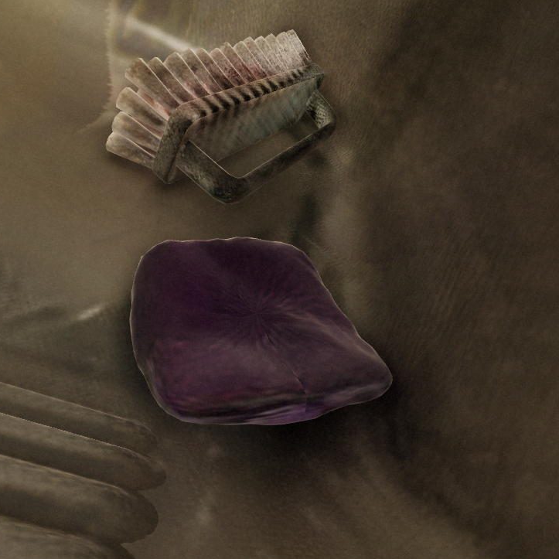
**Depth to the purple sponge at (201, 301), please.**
~0.138 m

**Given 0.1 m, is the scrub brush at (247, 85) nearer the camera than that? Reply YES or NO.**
NO

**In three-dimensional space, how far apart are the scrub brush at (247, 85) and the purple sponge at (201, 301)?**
~0.122 m

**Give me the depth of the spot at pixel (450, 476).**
~0.095 m

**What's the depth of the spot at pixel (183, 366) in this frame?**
~0.116 m

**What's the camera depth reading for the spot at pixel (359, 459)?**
~0.123 m

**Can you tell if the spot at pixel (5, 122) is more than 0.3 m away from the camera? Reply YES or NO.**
NO

